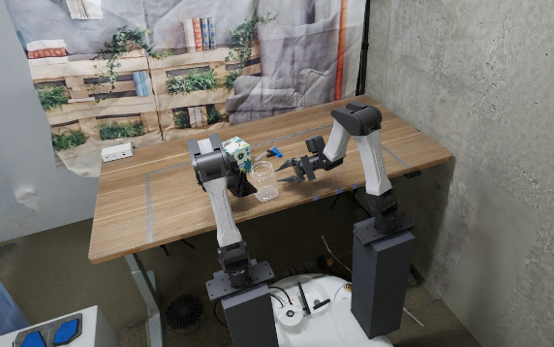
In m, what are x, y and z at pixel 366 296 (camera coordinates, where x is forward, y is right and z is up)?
(1.335, 0.324, -0.445)

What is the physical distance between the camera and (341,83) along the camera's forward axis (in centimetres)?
203.7

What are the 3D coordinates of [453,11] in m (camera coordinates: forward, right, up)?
(1.347, 0.645, 0.593)

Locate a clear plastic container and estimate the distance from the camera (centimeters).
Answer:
(263, 180), 133.8 centimeters

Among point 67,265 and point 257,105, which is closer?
point 257,105

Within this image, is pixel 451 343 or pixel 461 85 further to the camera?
pixel 451 343

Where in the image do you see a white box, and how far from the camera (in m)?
[117,150], 1.740 m

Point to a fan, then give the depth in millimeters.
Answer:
(188, 317), 1942 millimeters

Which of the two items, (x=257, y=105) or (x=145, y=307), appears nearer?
(x=257, y=105)

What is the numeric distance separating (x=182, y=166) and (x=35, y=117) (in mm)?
1331

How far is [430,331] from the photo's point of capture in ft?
5.946

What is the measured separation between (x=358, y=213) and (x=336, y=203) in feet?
0.700

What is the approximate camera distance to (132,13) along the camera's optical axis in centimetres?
148.0

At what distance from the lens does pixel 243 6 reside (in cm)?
162.1

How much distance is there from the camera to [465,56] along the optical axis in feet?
4.442

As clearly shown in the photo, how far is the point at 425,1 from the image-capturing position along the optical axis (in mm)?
1468

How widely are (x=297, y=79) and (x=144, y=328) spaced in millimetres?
1569

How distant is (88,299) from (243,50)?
66.97 inches

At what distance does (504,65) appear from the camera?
121.1cm

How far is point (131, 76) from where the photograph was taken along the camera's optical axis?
1624 mm
